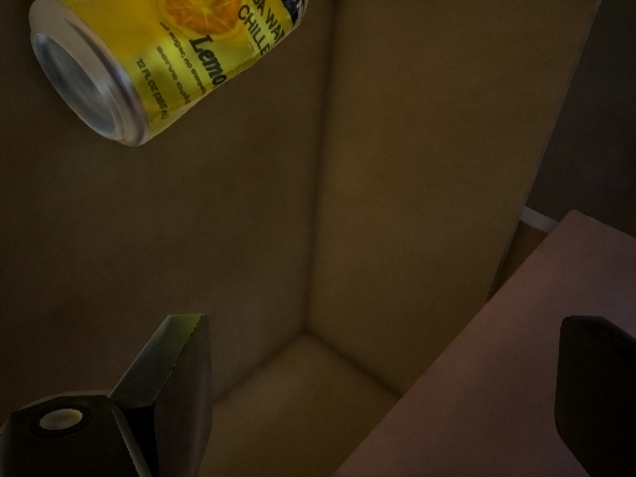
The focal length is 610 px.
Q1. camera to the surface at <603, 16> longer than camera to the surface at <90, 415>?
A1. yes

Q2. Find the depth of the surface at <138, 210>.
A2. 349 mm

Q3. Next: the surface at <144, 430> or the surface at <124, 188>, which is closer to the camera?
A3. the surface at <144, 430>

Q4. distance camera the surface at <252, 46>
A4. 251 mm

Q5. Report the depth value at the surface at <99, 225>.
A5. 331 mm

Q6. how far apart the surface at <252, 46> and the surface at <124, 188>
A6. 124 mm

